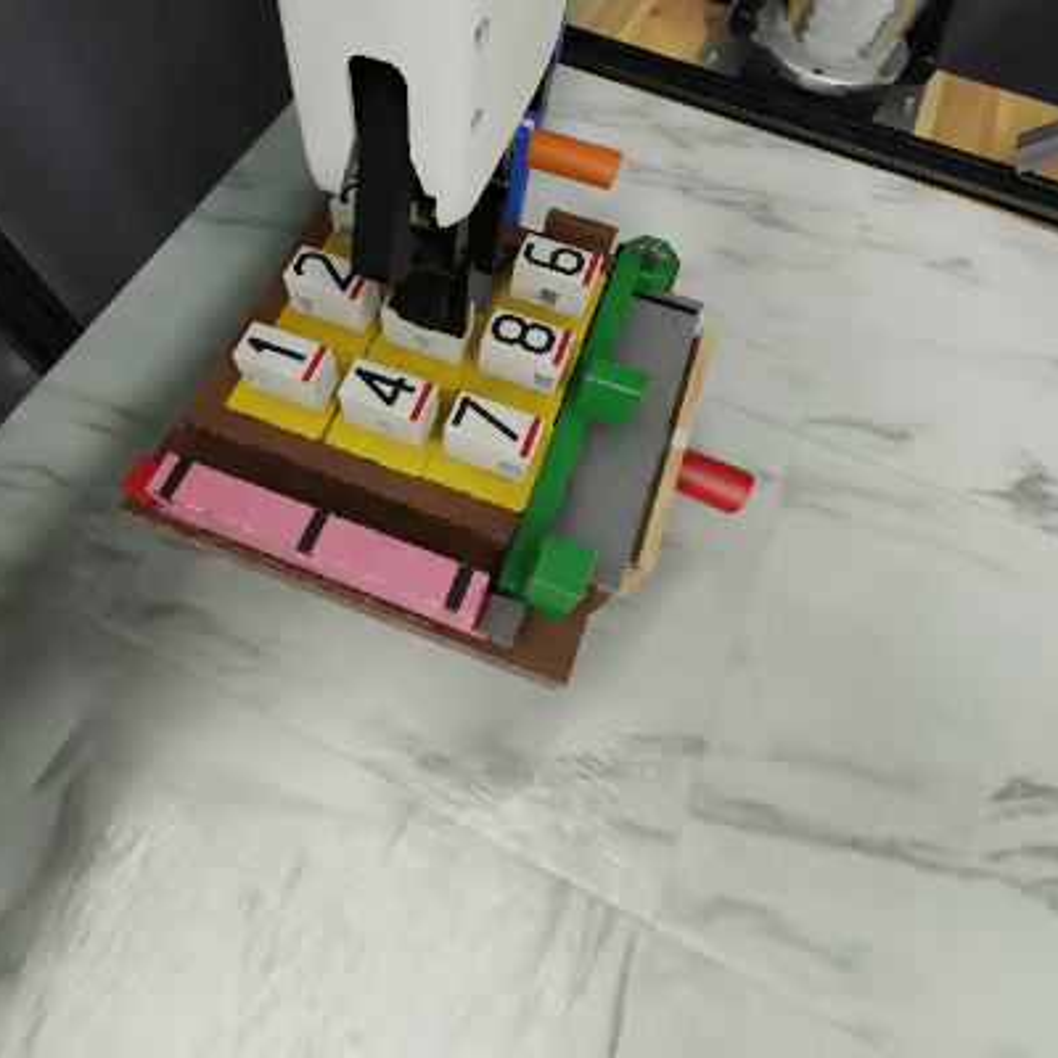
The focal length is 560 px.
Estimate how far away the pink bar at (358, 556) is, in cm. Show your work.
Actual span ≈ 13.9 cm
Opposite edges: (153, 477), (486, 606)
Span in pixels = sqrt((486 - 153)^2 + (606 - 477)^2) = 357 px
Distance from the camera = focal length * actual span / span in pixels = 560 * 13.9 / 357 = 21.8 cm
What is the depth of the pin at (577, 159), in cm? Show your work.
Actual span ≈ 4.2 cm
Opposite edges: (529, 145), (616, 171)
Span in pixels = sqrt((616 - 529)^2 + (171 - 145)^2) = 91 px
Distance from the camera = focal length * actual span / span in pixels = 560 * 4.2 / 91 = 25.8 cm
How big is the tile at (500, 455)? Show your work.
Actual span ≈ 4.8 cm
Opposite edges: (440, 433), (539, 470)
Span in pixels = sqrt((539 - 440)^2 + (470 - 433)^2) = 106 px
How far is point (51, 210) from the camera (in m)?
0.357
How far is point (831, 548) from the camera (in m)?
0.343
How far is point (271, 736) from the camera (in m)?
0.297
